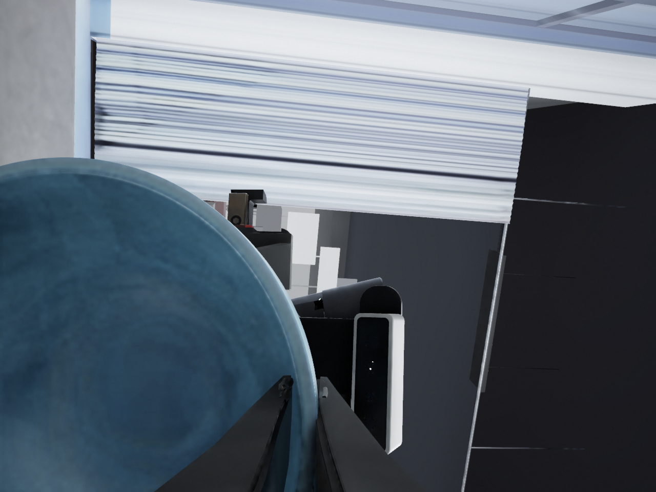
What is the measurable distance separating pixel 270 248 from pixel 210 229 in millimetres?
106

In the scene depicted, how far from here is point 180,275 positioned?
0.159m

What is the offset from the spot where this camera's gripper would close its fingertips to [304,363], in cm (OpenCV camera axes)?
(0.2, -1.3, -2.1)

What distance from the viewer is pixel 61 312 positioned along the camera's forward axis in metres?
0.162

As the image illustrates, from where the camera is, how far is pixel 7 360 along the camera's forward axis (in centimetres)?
15.7

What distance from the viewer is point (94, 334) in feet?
0.546

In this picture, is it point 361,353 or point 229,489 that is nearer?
point 229,489

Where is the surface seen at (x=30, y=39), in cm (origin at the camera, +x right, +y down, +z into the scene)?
(-34.8, -24.2, 59.6)

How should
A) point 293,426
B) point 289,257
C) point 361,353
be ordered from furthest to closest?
point 361,353 → point 289,257 → point 293,426

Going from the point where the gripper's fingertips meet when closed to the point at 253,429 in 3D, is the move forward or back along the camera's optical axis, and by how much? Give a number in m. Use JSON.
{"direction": "back", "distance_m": 0.030}

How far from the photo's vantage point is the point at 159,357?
0.167 meters

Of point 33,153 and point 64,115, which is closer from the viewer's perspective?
point 33,153

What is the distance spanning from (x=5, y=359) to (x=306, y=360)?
0.107 meters

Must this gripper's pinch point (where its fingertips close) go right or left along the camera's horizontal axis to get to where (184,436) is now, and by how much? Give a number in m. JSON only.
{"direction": "left", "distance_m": 0.039}

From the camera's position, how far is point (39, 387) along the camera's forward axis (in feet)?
0.530

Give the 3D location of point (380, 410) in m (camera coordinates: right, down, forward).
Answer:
(0.026, 0.082, 0.254)

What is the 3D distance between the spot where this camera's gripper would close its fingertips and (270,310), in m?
0.024

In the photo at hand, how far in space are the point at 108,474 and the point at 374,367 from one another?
135 millimetres

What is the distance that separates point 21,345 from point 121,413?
1.48 inches

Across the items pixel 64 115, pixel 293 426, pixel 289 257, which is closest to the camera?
pixel 293 426

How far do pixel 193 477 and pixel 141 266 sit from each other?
9.3cm

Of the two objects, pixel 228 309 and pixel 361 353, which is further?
pixel 361 353

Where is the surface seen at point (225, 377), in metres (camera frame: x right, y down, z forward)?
(-0.032, 0.042, 0.161)

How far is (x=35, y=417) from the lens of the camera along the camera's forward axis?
15.9cm

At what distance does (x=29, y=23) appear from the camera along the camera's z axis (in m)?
0.591

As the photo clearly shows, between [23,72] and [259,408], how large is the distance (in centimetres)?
62.8

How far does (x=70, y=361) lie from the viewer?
6.51 inches
